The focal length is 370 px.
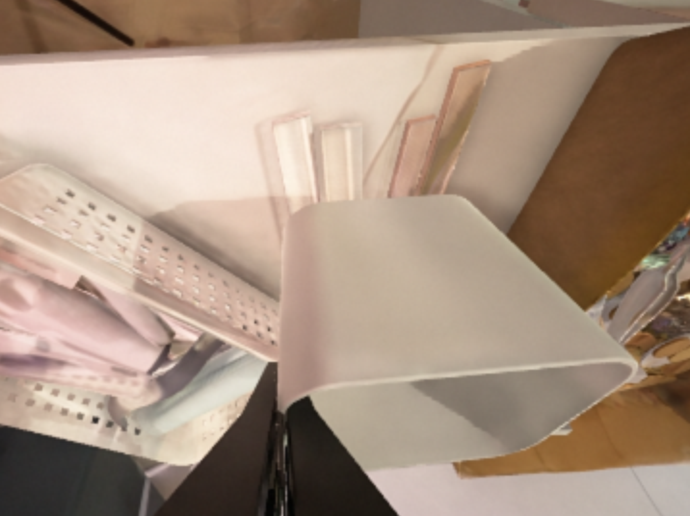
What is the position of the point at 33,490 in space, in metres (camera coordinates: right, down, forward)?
(-0.258, 0.191, 0.272)

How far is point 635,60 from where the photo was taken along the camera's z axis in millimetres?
173

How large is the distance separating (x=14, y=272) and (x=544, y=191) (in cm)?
28.7

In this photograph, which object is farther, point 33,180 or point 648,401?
point 648,401

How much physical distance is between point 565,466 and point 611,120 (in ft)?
0.991

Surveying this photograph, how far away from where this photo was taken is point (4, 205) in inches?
4.84

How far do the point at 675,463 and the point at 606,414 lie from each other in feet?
0.186

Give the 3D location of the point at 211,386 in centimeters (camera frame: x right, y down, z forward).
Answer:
(-9.3, 8.6, 24.0)

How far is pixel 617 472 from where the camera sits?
0.426 metres

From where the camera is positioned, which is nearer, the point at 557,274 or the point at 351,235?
the point at 351,235

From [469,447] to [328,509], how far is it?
0.358ft

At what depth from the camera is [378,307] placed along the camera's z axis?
105 mm

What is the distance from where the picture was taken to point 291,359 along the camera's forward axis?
0.095 metres

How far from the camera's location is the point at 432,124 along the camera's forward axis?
0.183 meters

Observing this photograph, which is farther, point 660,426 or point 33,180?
point 660,426

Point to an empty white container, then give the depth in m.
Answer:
(434, 305), 0.107 m

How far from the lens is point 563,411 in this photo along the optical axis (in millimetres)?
134

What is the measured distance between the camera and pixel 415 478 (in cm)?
39.4
